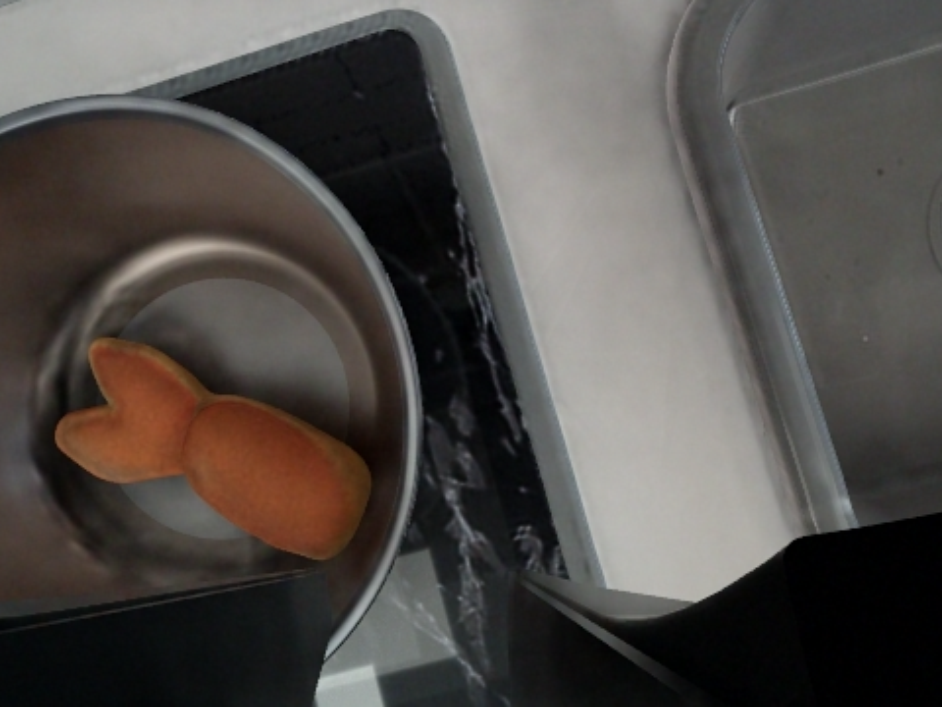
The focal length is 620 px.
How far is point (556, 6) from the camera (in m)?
0.16
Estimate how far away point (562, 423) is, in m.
0.16
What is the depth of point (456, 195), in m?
0.16
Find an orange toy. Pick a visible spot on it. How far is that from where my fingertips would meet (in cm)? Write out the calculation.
Where the fingertips would meet: at (418, 595), depth ≈ 9.5 cm
Orange toy: at (126, 440), depth ≈ 14.5 cm
Ahead = object depth - fingertip depth = 14.5 - 9.5 = 5.0 cm
Right of the fingertips ≈ -7.4 cm
Down from the fingertips ≈ -1.7 cm
Straight-line distance = sqrt(ahead^2 + right^2 + down^2) = sqrt(5.0^2 + (-7.4)^2 + (-1.7)^2) = 9.1 cm
